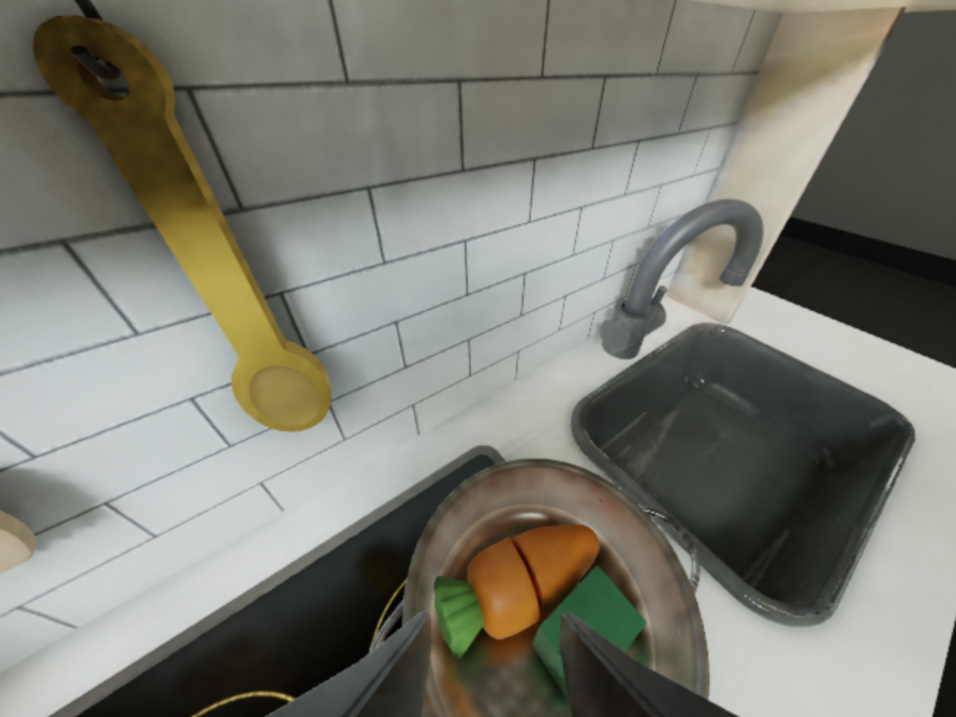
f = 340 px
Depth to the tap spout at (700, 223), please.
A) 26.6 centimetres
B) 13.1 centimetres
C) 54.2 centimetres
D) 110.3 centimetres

A)

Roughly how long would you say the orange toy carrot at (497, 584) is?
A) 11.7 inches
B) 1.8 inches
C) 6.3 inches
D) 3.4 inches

D)

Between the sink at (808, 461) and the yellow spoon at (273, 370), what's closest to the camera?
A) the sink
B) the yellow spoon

B)

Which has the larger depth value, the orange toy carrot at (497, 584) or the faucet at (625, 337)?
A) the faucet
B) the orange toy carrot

A)

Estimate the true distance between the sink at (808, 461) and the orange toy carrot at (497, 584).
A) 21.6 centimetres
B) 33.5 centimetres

B)

